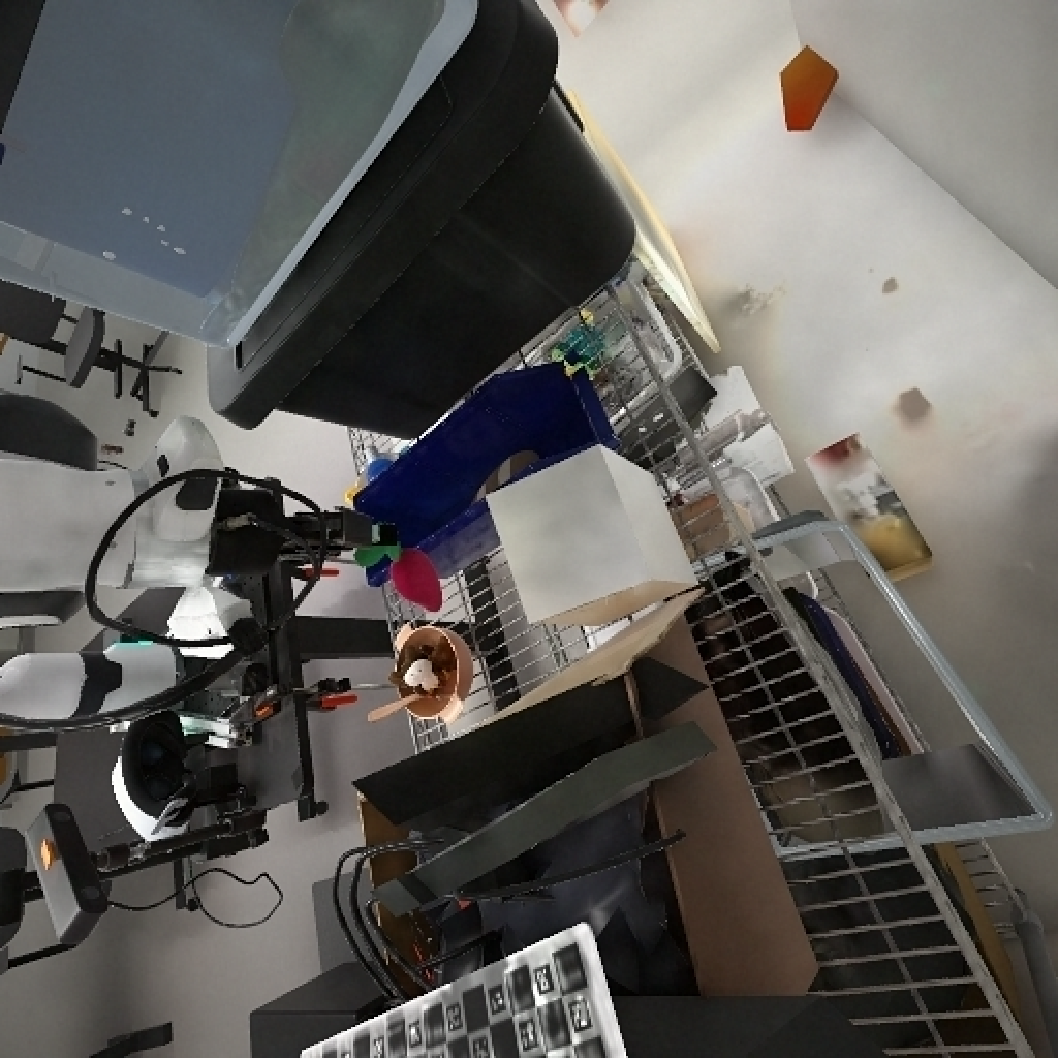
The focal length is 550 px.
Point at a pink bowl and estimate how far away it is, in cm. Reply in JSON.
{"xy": [461, 651], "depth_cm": 70.5}
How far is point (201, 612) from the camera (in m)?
0.410
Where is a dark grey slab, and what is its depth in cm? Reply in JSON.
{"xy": [666, 755], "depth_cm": 35.8}
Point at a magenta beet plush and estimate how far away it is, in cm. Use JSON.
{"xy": [426, 581], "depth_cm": 57.0}
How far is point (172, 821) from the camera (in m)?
0.871
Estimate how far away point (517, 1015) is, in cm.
31.3
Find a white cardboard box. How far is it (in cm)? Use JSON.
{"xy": [592, 517], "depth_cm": 50.7}
